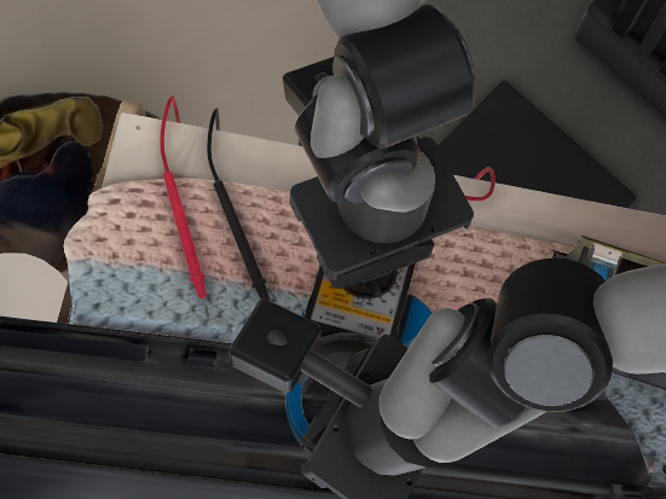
How far are the black meter test probe seen at [235, 222] and the red meter test probe seen at [180, 218] from each other? No need to be exact. Answer in a sentence.
=> I'd say 0.04 m.
How far back from the lens is the black meter test probe seen at [235, 222]? No need to be exact. Tell me briefly.
=> Roughly 1.11 m from the viewpoint.
So how far away from us is the point at [233, 294] in this picture? No need to be exact. Tell me briefly.
=> Close to 1.10 m.
Depth to the point at [245, 259], please. No need to be exact. Tell me briefly.
=> Somewhere near 1.10 m.
Could you estimate how far the red meter test probe seen at [180, 218] is from the camera? No need to be exact. Tell me briefly.
=> Depth: 1.11 m.
Quick one: depth of the point at [434, 285]? No need to be exact. Answer in a sentence.
=> That's 1.11 m.
In the actual world, the point at [245, 259] is how far from the point at [82, 318]? No need to be exact. Tell me briefly.
=> Roughly 0.12 m in a straight line.
How far is the point at [82, 318] from where the picture was taken? No need to be exact. Answer in a sentence.
=> The depth is 1.09 m.
